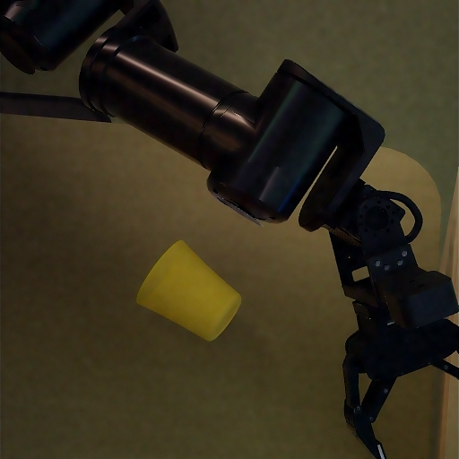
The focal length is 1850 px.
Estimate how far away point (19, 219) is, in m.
1.910
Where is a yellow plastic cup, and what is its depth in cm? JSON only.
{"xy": [186, 295], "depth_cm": 179.4}
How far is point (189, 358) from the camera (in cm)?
182.7
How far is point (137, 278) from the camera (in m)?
1.874
